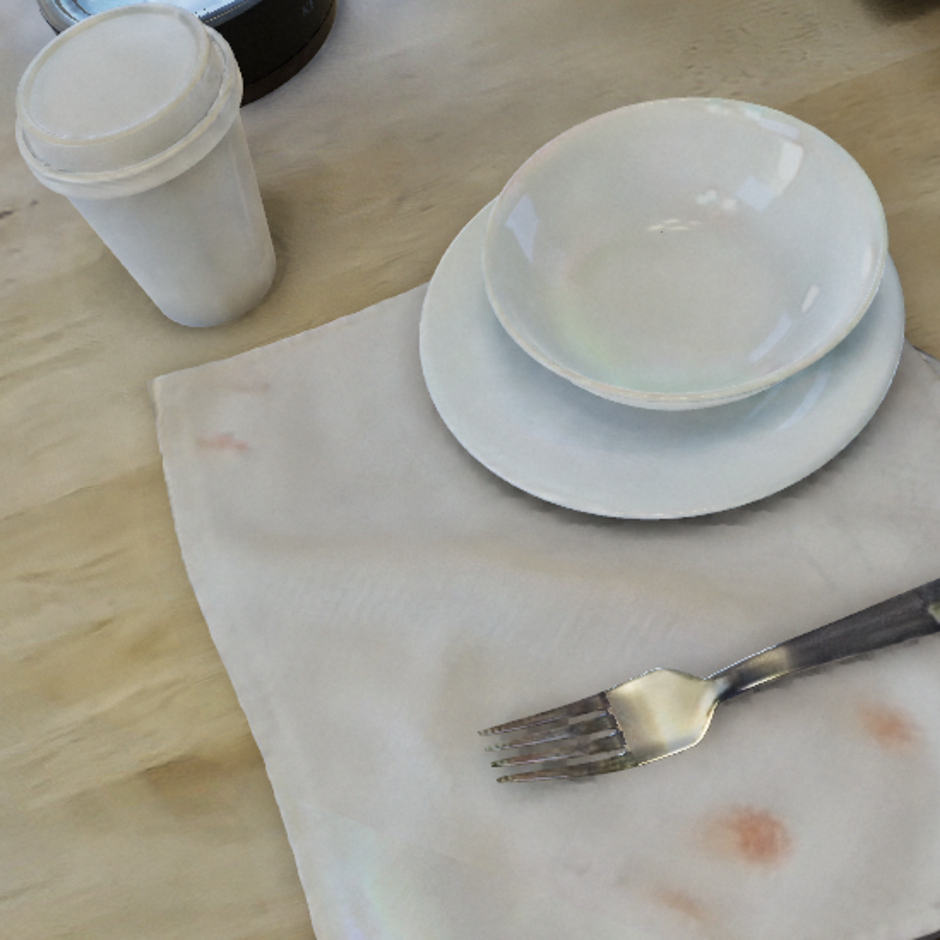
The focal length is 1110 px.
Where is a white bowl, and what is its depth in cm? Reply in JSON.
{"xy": [625, 201], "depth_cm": 44.7}
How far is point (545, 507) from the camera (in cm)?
40.5
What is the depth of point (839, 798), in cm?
33.0
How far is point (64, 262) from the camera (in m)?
0.544
